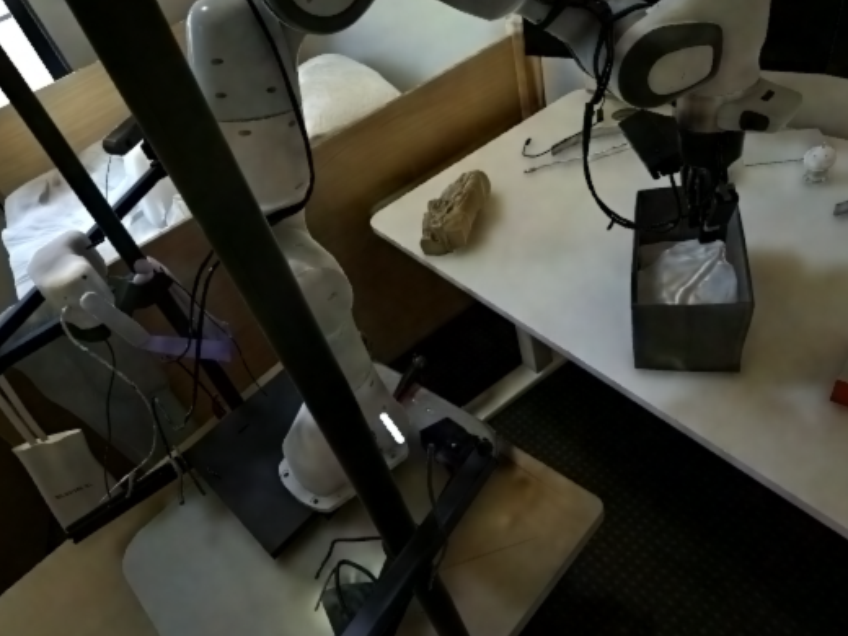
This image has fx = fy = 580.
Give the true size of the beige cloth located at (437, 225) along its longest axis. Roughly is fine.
8 in

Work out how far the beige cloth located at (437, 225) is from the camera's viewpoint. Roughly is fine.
47 in

